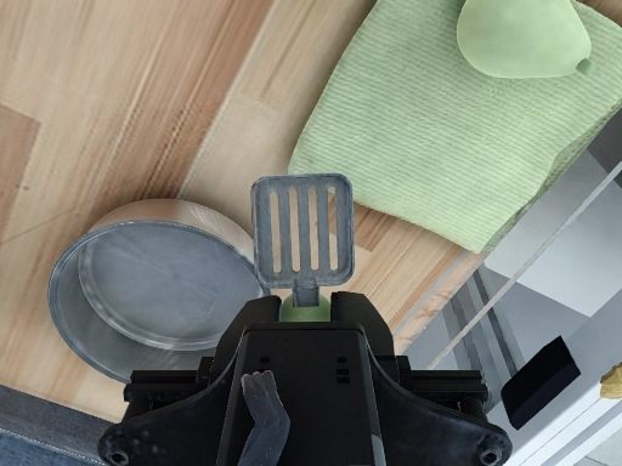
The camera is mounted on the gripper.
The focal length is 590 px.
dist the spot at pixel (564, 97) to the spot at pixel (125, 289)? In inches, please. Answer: 8 inches.
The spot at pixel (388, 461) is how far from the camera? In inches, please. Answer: 6 inches.
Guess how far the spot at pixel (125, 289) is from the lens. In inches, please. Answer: 11 inches.
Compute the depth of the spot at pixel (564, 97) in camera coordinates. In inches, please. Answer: 9 inches.
